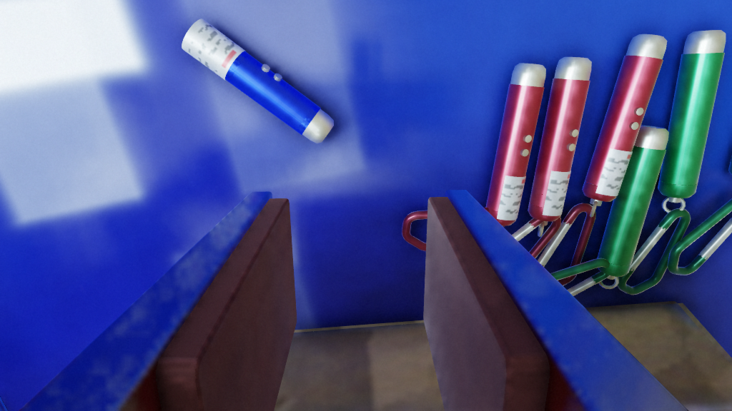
Input: please estimate depth for the green pen light at (697, 99)
Report lengths in cm. Return JSON.
Output: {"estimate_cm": 16.6}
Input: Is the red pen light at (558, 165) nearer than 10 cm to the camera or not? Return JSON.
Output: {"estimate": false}
Input: camera to the spot at pixel (640, 212) distance pls
Report lengths in cm. Return JSON.
Output: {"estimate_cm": 17.9}
Input: What depth does the camera see the spot at pixel (601, 266) at? Report lengths in cm. Return JSON.
Output: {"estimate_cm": 18.8}
Input: What's the depth of the blue pen light at (256, 80) in this frame? Report lengths in cm. Return JSON.
Output: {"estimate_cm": 16.1}
Input: How far away does the spot at pixel (541, 128) sit from the point where this was shot? Report lengths in cm. Return JSON.
Output: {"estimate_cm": 18.1}
Input: What distance separates the spot at pixel (331, 179) from the camera? Report lengths in cm. Return JSON.
Output: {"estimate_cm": 18.7}
